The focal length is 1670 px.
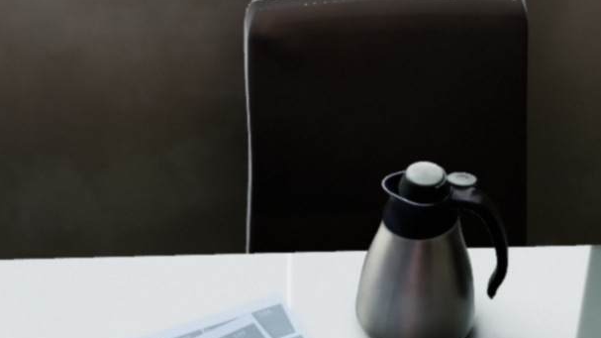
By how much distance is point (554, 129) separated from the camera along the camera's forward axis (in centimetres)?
239.5

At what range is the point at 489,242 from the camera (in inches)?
88.79

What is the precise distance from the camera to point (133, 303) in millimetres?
1932

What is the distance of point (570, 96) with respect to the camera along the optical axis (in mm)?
2360

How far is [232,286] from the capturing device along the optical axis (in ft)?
6.414

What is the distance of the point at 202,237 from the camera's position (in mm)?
2438

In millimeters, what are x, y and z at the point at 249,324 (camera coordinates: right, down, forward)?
(-58, 176, 1897)

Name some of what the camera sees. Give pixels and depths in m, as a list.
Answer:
- steel thermos jug (432, 301): 1.828 m

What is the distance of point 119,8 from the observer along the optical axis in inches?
84.98

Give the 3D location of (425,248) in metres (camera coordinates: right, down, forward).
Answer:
(0.133, 0.085, 1.799)

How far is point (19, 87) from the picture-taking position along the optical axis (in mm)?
2218

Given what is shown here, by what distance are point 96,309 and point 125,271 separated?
0.071 metres
